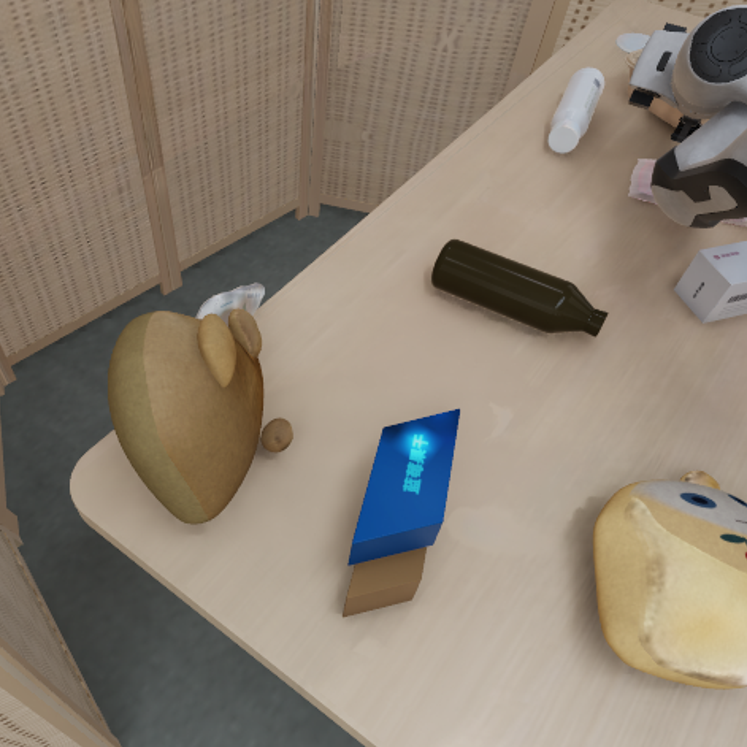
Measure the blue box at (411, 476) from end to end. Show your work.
True size ≈ 12.9 cm
Edge pixels: (391, 554), (428, 415)
Size in pixels = sqrt((428 - 391)^2 + (554 - 415)^2) = 144 px
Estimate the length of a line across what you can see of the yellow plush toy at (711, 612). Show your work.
True size ≈ 19.3 cm
Edge pixels: (685, 474), (726, 689)
Size in pixels = sqrt((726 - 685)^2 + (689 - 474)^2) = 219 px
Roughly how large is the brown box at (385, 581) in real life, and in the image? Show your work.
True size ≈ 6.7 cm
Edge pixels: (347, 591), (423, 572)
Size in pixels = sqrt((423 - 347)^2 + (591 - 572)^2) = 78 px
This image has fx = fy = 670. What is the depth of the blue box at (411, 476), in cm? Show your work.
Distance from the camera = focal length * true size / size in pixels = 670 * 12.9 / 144 = 60.0 cm
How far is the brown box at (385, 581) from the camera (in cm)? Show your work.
Distance from the camera = focal length * true size / size in pixels = 670 * 6.7 / 78 = 57.6 cm
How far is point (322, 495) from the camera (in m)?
0.662
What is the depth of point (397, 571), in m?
0.566
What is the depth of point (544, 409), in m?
0.723
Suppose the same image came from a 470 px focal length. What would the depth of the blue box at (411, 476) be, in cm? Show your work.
Distance from the camera = focal length * true size / size in pixels = 470 * 12.9 / 144 = 42.1 cm
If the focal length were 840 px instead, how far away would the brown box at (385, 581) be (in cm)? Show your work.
Distance from the camera = focal length * true size / size in pixels = 840 * 6.7 / 78 = 72.2 cm
